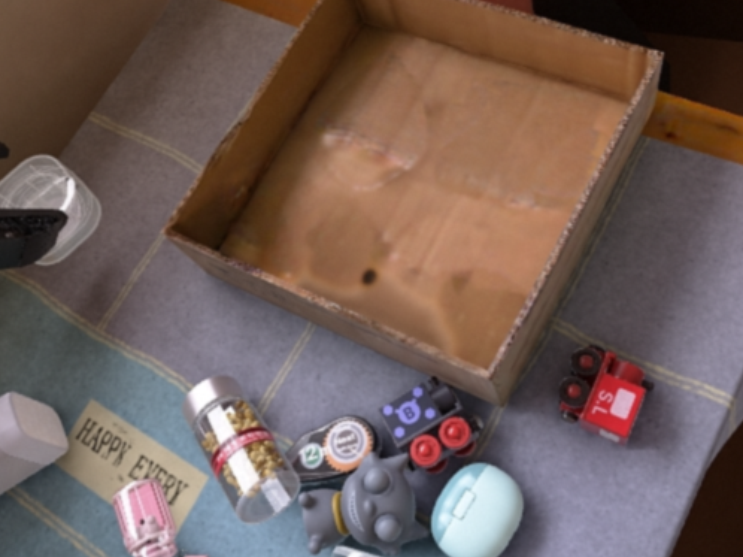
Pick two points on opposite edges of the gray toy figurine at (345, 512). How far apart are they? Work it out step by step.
Physical size ≈ 6.8 cm
Edges: (304, 523), (414, 495)
Size in the image = √((414 − 304)² + (523 − 495)²) = 114 px
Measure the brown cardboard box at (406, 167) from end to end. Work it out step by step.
Physical size ≈ 25.8 cm
Edges: (327, 329), (488, 3)
Size in the image = √((488 − 327)² + (329 − 3)²) = 364 px
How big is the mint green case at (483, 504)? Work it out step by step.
Physical size ≈ 5.8 cm
Edges: (449, 556), (504, 473)
Size in the image = √((504 − 449)² + (556 − 473)²) = 100 px
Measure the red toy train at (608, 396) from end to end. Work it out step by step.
Physical size ≈ 4.5 cm
Edges: (568, 376), (638, 411)
Size in the image = √((638 − 568)² + (411 − 376)²) = 78 px
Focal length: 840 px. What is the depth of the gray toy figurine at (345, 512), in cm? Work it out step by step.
Depth = focal length × physical size / size in the image = 840 × 6.8 / 114 = 50.1 cm
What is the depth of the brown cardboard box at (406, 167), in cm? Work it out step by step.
Depth = focal length × physical size / size in the image = 840 × 25.8 / 364 = 59.5 cm
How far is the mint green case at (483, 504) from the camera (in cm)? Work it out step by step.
Depth = focal length × physical size / size in the image = 840 × 5.8 / 100 = 48.7 cm
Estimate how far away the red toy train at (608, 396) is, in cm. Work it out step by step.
Depth = focal length × physical size / size in the image = 840 × 4.5 / 78 = 48.5 cm
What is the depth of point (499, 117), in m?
0.62
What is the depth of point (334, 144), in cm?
64.0
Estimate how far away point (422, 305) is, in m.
0.57
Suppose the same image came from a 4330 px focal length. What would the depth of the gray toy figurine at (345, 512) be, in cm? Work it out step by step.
Depth = focal length × physical size / size in the image = 4330 × 6.8 / 114 = 258.3 cm
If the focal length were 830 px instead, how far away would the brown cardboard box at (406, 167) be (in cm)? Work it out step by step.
Depth = focal length × physical size / size in the image = 830 × 25.8 / 364 = 58.8 cm
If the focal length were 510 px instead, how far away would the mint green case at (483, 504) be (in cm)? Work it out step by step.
Depth = focal length × physical size / size in the image = 510 × 5.8 / 100 = 29.6 cm
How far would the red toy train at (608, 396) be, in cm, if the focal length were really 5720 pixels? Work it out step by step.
Depth = focal length × physical size / size in the image = 5720 × 4.5 / 78 = 330.0 cm
